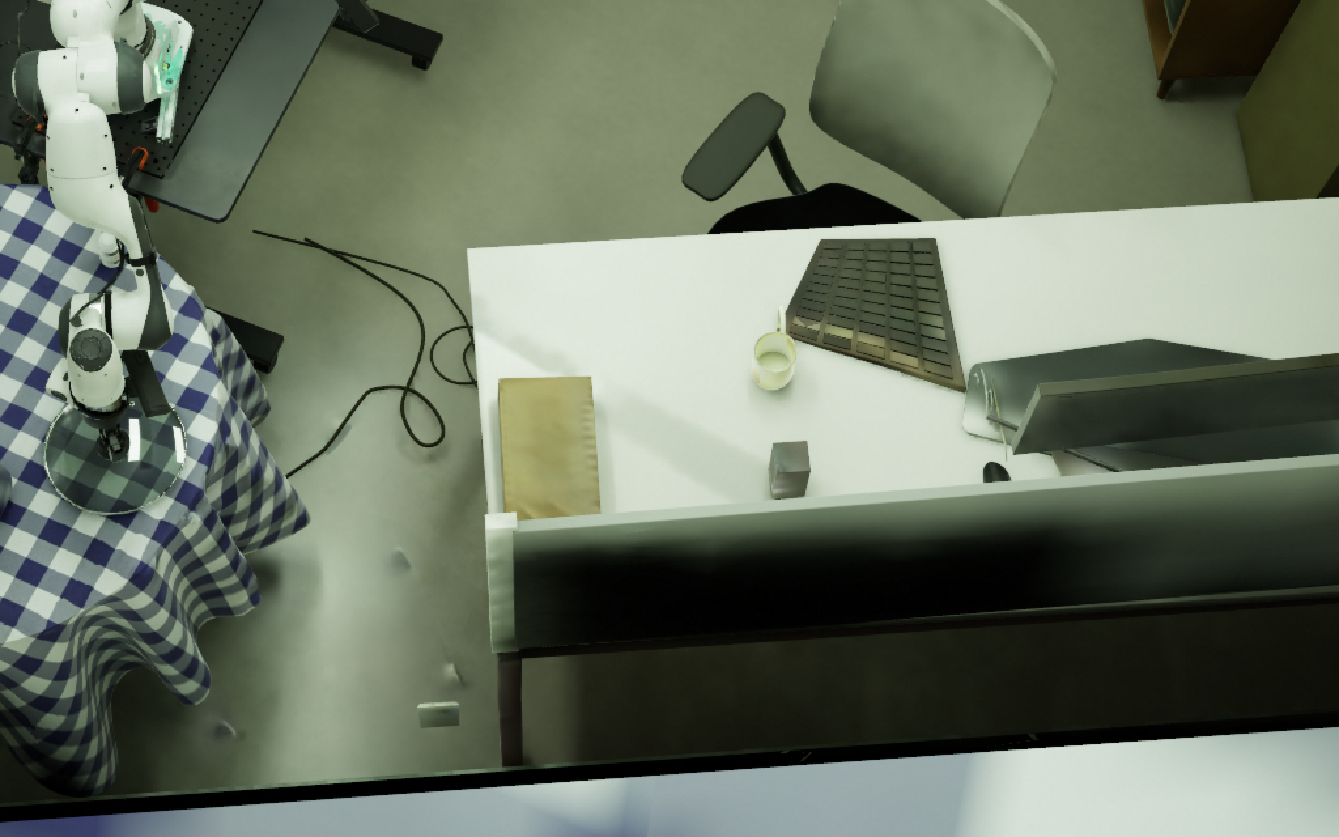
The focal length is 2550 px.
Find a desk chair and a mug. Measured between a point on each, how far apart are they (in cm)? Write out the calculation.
Desk chair: pixel (955, 75), depth ≈ 468.2 cm
Mug: pixel (774, 358), depth ≈ 459.3 cm
Difference across the image ≈ 62.0 cm
Depth difference = 468.2 - 459.3 = 8.9 cm
Distance = sqrt(difference across the image^2 + depth difference^2) = sqrt(62.0^2 + 8.9^2) = 62.6 cm
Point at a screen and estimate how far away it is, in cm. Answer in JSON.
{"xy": [1075, 427], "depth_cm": 423.6}
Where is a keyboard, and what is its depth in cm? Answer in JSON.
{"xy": [878, 304], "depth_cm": 464.5}
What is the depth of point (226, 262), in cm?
547.0
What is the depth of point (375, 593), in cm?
517.4
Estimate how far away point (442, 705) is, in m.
4.531
